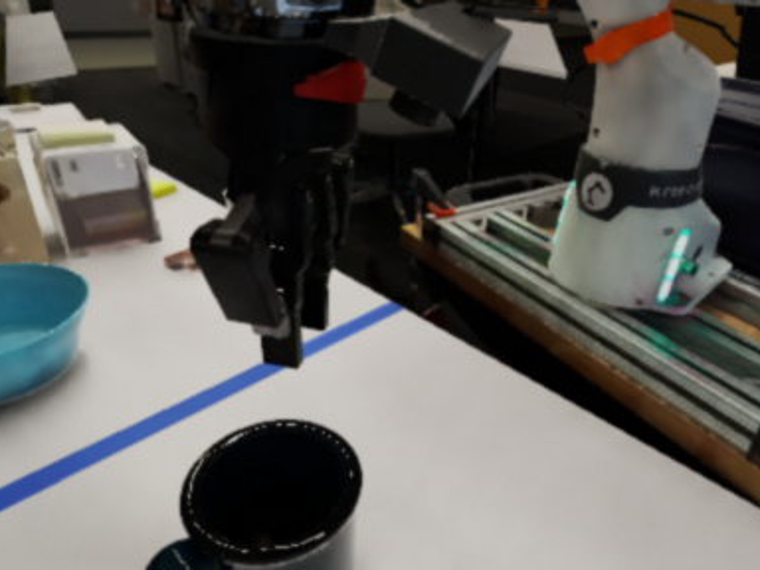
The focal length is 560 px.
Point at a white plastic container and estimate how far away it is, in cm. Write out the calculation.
Location: (94, 214)
Edges: (87, 144), (108, 251)
Span in the image = sqrt((108 - 87)**2 + (251 - 144)**2) = 109 px
Physical span ~ 14.5 cm
Depth = focal length * physical span / span in the image = 560 * 14.5 / 109 = 74.5 cm
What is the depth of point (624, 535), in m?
0.43
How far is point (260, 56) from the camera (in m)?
0.23
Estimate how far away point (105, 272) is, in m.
0.71
